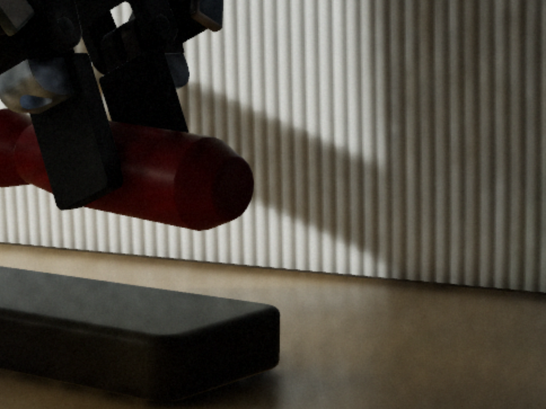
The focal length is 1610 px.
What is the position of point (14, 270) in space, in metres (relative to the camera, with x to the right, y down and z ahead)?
(-0.093, 0.024, 0.574)

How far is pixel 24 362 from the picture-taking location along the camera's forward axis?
0.503 m

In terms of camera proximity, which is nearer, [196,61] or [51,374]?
[51,374]

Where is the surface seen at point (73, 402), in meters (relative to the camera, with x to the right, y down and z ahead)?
(-0.059, 0.059, 0.478)

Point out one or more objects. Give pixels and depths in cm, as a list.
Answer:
- black rectangular block [179,328]: 48.4 cm
- screwdriver [194,165]: 41.0 cm

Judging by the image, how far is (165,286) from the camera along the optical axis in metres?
0.657

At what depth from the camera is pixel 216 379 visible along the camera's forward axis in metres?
0.489

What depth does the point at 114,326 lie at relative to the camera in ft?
1.593

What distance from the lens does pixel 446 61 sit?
0.642 m

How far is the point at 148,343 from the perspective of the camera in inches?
18.62

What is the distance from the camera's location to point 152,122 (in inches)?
17.57

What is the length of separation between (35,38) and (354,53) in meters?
0.256

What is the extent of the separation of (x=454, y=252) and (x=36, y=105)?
0.887ft

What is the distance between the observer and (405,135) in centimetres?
65.6

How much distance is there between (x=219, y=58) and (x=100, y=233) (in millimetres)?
103

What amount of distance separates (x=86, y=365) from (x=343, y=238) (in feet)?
0.684

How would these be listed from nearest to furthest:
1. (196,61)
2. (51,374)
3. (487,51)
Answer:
1. (51,374)
2. (487,51)
3. (196,61)
